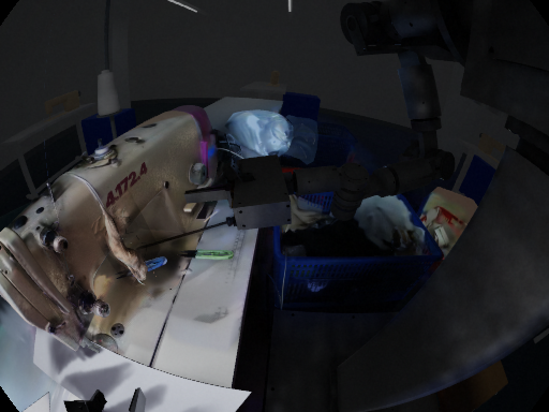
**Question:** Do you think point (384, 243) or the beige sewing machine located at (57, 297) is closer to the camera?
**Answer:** The beige sewing machine located at (57, 297).

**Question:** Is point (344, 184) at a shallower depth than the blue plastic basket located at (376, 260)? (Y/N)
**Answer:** Y.

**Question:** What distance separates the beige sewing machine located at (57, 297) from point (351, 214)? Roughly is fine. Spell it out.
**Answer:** Forty-eight centimetres.

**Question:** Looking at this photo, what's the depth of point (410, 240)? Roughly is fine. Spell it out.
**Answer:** Seventy-four centimetres.

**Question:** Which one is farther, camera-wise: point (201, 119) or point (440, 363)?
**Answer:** Point (201, 119).

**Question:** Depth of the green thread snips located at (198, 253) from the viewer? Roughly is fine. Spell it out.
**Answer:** Thirty-nine centimetres.

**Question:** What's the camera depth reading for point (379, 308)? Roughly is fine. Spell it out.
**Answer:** Eighty-four centimetres.

